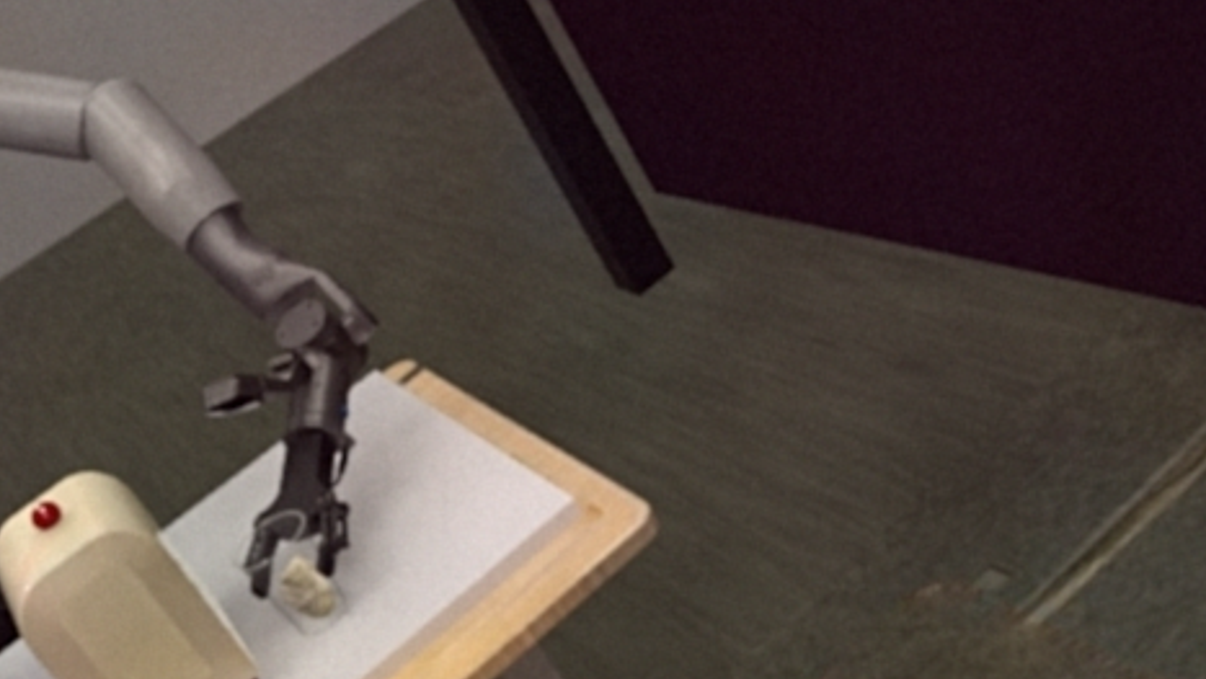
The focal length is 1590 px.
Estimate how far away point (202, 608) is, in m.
1.321
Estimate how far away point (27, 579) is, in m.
1.261
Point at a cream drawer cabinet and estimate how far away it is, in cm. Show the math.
Pixel: (140, 613)
Edge pixels: (50, 673), (188, 566)
Apparent span = √((188 - 50)² + (673 - 566)²) = 175 px
Actual span ≈ 13.6 cm
Depth = focal length × actual span / apparent span = 1590 × 13.6 / 175 = 123.6 cm
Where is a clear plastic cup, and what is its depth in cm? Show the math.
Pixel: (277, 558)
Edge pixels: (255, 528), (342, 614)
Apparent span = √((342 - 255)² + (614 - 528)²) = 122 px
Actual span ≈ 10.9 cm
Depth = focal length × actual span / apparent span = 1590 × 10.9 / 122 = 142.1 cm
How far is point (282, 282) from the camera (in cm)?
158.2
